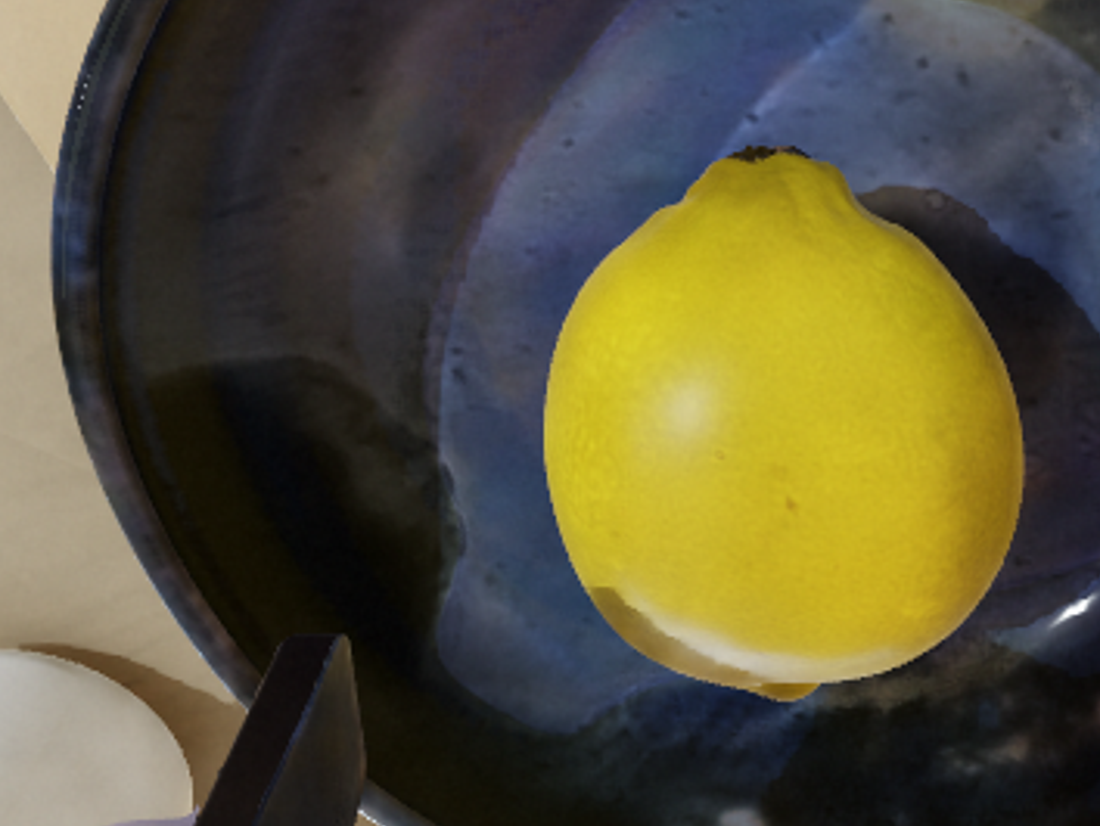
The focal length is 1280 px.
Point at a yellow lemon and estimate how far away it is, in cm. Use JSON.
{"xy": [809, 361], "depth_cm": 15.4}
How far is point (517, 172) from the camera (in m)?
0.20
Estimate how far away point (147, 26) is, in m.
0.14
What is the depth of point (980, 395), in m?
0.16
